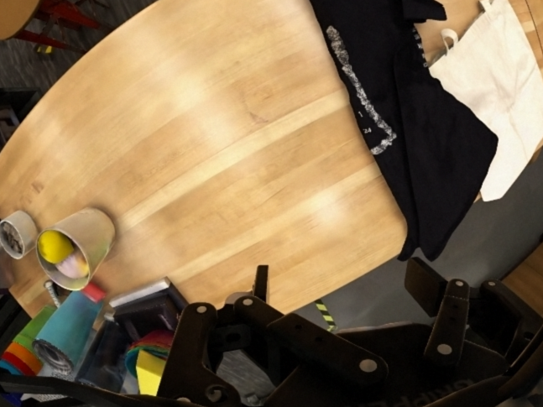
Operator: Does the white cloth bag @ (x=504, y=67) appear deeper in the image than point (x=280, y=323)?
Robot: Yes
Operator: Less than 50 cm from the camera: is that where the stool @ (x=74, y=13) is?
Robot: No
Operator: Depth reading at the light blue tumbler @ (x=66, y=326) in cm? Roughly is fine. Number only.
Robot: 32
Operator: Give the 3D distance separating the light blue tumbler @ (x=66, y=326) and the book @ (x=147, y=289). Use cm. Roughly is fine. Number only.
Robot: 17
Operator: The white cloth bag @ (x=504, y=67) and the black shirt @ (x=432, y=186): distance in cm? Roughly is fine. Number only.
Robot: 34
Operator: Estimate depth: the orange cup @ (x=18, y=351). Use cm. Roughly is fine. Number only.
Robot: 29
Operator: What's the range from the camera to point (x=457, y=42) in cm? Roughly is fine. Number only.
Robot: 33
